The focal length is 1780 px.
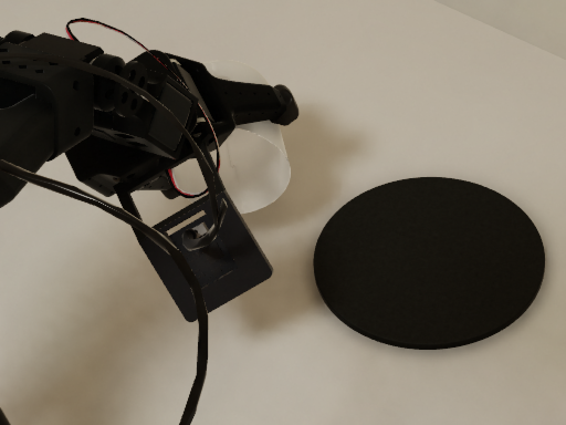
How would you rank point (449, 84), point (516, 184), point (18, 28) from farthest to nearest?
point (18, 28), point (449, 84), point (516, 184)

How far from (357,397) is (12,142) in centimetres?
26.3

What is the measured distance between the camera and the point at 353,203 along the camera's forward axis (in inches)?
38.00

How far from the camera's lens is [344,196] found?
3.203 feet

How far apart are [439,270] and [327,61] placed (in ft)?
0.616

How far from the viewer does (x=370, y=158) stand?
3.267ft

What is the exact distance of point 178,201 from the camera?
98.3cm

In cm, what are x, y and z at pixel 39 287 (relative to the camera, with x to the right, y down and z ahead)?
(-13.0, 4.0, 94.6)

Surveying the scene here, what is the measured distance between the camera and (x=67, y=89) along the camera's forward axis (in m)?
0.722

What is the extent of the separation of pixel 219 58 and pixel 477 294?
249 mm

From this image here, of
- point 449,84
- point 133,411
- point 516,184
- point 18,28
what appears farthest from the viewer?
point 18,28

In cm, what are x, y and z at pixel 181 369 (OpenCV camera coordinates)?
(-5.1, 7.9, 89.7)

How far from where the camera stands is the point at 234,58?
3.502 feet

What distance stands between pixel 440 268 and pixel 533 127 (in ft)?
0.407

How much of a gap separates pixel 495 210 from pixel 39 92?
0.320 m

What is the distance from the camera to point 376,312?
90.8cm

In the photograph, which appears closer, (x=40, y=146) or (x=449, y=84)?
(x=40, y=146)

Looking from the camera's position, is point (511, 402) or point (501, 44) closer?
point (511, 402)

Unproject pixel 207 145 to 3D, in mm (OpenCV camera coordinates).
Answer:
(-35, -31, 833)

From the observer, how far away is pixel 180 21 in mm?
1096

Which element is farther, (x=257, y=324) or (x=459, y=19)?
(x=459, y=19)

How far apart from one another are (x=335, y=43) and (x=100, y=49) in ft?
1.083

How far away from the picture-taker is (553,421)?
856 mm
